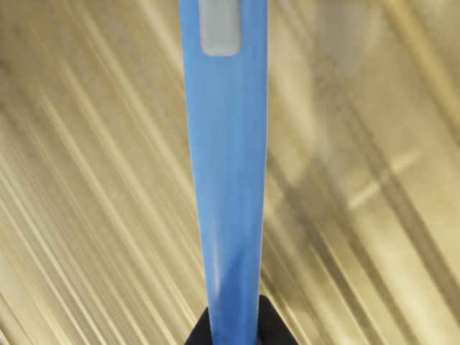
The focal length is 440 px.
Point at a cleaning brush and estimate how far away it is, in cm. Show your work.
Pixel: (215, 95)
Opposite edges: (192, 172), (265, 172)
Size in the image = 265 - 192 = 73 px
Physical size ≈ 1.1 cm
Depth = focal length * physical size / size in the image = 440 * 1.1 / 73 = 6.6 cm
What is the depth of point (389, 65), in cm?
7.3
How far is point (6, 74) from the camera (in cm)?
16.5
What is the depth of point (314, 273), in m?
0.10
